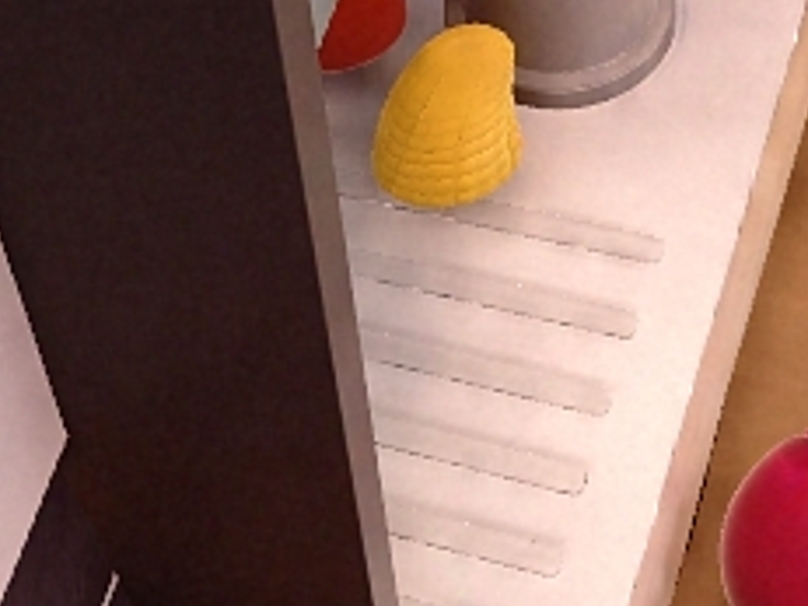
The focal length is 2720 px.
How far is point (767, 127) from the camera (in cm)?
57.1
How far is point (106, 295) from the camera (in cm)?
38.9
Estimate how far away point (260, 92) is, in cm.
33.3
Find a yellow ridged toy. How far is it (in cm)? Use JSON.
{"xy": [452, 82], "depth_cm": 54.3}
